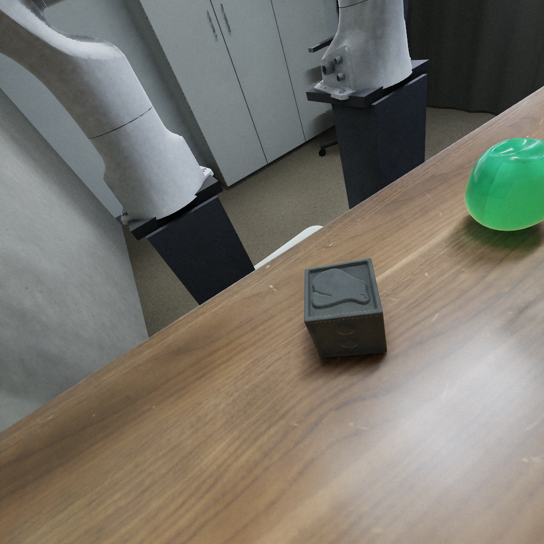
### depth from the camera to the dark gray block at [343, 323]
21.0 centimetres

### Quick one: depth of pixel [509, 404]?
18.3 centimetres

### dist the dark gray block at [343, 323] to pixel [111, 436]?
22.2 centimetres

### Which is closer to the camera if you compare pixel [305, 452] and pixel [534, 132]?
Pixel [305, 452]

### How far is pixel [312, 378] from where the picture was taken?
23.5 centimetres

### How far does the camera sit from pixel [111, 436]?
25.6 centimetres

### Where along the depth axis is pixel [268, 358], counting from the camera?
26.1 centimetres

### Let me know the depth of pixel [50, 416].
29.4 centimetres

